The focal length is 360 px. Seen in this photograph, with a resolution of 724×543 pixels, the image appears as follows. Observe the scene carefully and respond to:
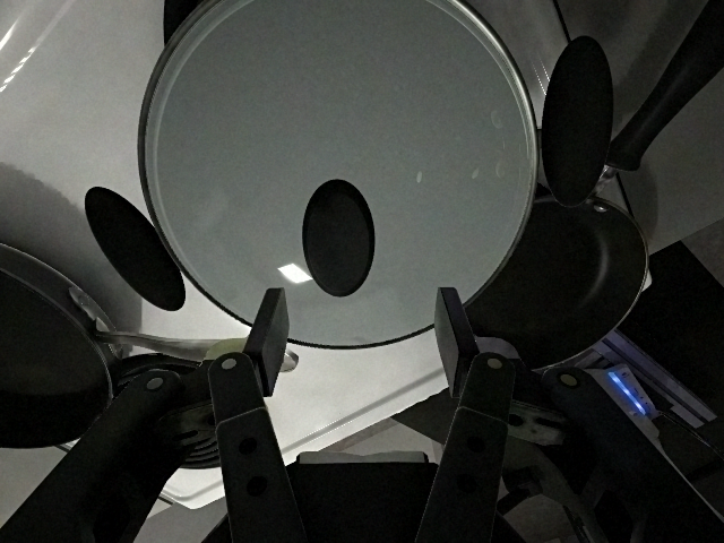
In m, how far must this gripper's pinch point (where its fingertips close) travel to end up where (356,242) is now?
0.035

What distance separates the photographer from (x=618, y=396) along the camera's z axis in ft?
1.873

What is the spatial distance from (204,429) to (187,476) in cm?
58.9

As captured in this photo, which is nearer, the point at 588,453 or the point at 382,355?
the point at 588,453

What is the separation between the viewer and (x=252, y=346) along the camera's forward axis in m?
0.112

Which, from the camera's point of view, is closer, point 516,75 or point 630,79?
point 516,75

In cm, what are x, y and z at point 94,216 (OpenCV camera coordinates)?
(-16.4, -3.4, 22.3)

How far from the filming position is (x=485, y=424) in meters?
0.082

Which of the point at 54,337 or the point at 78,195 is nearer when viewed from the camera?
the point at 78,195

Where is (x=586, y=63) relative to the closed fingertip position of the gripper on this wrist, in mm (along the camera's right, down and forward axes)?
(118, -121, 38)

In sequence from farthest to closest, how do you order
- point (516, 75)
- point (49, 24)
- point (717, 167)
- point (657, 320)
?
point (657, 320), point (717, 167), point (49, 24), point (516, 75)

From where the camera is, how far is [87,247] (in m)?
0.364

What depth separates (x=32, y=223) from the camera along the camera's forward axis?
35.0 centimetres

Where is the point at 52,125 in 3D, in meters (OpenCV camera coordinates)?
(-0.261, -0.124, 0.306)

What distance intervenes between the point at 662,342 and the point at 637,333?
0.252ft

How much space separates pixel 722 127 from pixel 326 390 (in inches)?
19.18

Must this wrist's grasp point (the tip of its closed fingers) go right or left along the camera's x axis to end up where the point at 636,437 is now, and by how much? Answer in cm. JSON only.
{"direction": "right", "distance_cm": 6.3}

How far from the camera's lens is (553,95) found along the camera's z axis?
203 mm

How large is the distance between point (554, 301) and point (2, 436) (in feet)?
2.134

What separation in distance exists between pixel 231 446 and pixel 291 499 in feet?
0.059

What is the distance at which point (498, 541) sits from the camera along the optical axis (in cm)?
6.8

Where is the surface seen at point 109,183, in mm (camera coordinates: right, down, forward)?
(-232, -80, 333)

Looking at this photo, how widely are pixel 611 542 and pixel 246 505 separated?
0.081 m

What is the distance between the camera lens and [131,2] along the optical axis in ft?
0.871

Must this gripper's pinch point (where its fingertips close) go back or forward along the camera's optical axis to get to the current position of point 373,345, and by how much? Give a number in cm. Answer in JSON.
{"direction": "forward", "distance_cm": 12.3}

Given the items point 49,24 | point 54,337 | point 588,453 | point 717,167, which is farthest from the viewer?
point 54,337

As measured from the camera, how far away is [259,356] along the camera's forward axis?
111 mm
